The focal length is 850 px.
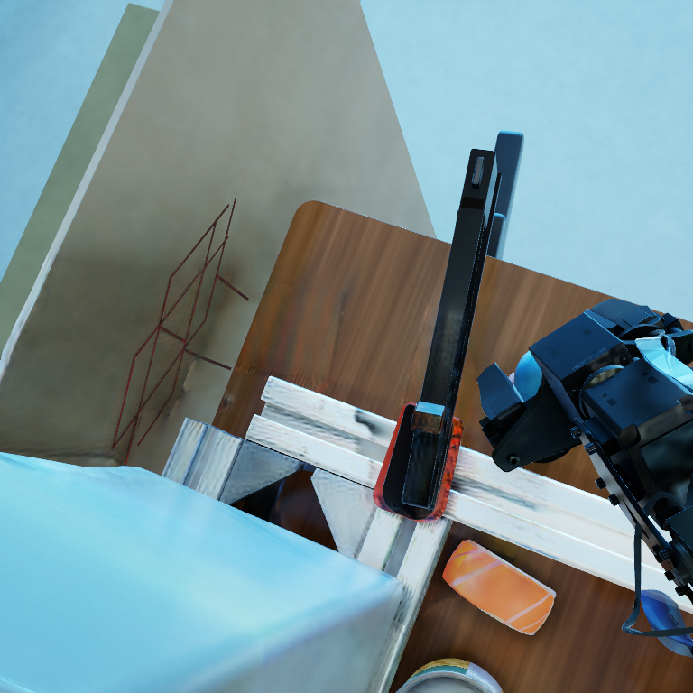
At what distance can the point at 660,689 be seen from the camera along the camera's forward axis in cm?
45.4

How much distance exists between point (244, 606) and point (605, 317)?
236 mm

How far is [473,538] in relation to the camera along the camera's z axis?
489 mm

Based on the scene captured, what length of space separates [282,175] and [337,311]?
133 mm

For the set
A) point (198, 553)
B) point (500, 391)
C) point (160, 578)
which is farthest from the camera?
point (500, 391)

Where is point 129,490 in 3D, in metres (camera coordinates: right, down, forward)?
(-0.096, 0.064, 0.375)

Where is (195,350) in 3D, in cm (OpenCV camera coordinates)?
(-10.3, 0.3, 57.4)

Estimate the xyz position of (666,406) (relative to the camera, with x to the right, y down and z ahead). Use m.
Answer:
(0.106, 0.020, 0.279)

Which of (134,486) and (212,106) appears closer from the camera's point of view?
(134,486)

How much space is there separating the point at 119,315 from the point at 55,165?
0.368 meters

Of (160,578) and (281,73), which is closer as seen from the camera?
(160,578)

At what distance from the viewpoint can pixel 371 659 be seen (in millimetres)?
416

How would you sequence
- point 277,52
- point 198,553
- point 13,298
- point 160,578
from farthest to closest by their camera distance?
point 13,298 > point 277,52 > point 198,553 > point 160,578

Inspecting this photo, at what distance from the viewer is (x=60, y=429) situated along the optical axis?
1.486 ft

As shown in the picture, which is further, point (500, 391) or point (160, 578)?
point (500, 391)

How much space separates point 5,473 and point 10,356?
0.368ft

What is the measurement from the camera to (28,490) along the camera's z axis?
0.279m

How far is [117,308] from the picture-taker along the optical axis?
1.523 ft

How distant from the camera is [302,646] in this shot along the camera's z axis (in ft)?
0.807

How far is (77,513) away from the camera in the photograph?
27.2cm

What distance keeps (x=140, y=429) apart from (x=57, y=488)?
23.5 cm

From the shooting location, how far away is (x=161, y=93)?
43.2 cm

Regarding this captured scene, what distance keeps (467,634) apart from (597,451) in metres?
0.230
